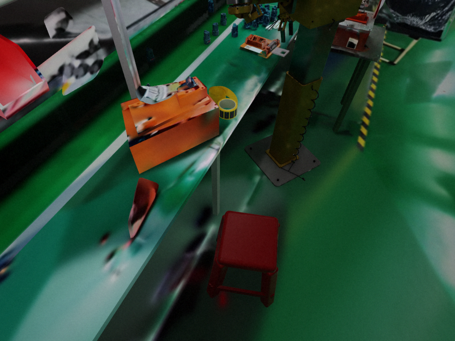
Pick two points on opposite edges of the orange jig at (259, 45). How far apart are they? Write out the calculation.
Real size: about 29.6 cm
Opposite edges: (243, 43), (289, 51)
Apparent size = sqrt((289 - 243)^2 + (51 - 43)^2) = 47 px
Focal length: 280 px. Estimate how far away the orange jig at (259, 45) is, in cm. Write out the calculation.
Distance = focal length * real size / apparent size = 280 * 29.6 / 47 = 176.3 cm
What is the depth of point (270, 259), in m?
1.236
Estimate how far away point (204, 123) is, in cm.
116.2
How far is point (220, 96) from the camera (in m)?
1.394
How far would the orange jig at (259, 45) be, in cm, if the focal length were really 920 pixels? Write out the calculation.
Distance = focal length * real size / apparent size = 920 * 29.6 / 47 = 579.4 cm
